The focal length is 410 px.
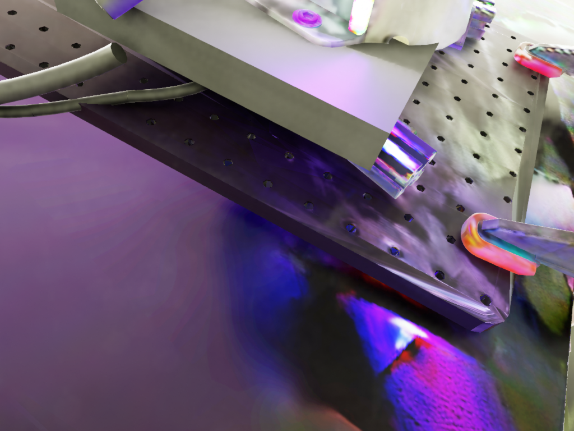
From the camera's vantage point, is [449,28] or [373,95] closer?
[373,95]

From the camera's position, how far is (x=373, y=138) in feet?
0.643

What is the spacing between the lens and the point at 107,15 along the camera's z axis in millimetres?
221

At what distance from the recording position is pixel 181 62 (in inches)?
8.62

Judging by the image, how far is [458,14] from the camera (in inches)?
9.49

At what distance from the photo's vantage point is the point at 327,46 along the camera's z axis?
0.721 feet

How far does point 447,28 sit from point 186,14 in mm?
150

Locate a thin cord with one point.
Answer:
[55,105]

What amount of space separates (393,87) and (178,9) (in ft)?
0.391

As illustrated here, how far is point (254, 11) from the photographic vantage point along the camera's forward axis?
22.7 cm

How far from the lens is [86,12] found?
226 millimetres

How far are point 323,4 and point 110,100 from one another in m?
0.132

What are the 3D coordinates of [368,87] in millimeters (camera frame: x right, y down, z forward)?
(41, -64, 207)

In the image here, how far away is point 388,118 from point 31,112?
192 millimetres

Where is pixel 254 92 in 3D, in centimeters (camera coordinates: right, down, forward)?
(-1.7, -6.3, 21.1)

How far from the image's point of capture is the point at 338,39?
0.722 feet

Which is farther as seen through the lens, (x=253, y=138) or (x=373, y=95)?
(x=253, y=138)
